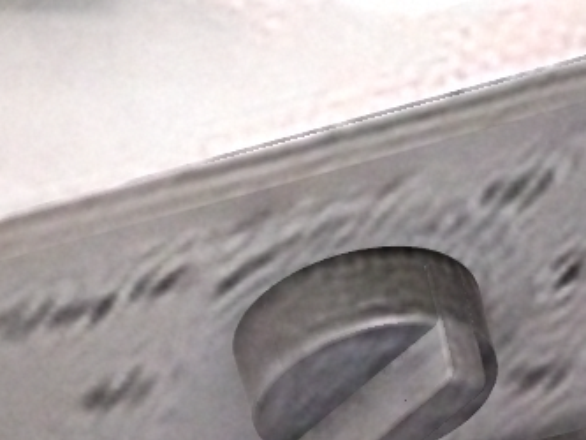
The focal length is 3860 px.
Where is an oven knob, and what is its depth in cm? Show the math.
Pixel: (342, 370)
Edge pixels: (253, 424), (481, 300)
Size in the image = √((481 - 253)² + (424 - 300)²) = 260 px
Actual size ≈ 3.9 cm
Distance from the camera = focal length · actual size / size in the image = 3860 · 3.9 / 260 = 57.9 cm
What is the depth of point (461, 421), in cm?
58.9
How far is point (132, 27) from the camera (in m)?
0.547
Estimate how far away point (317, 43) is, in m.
0.540
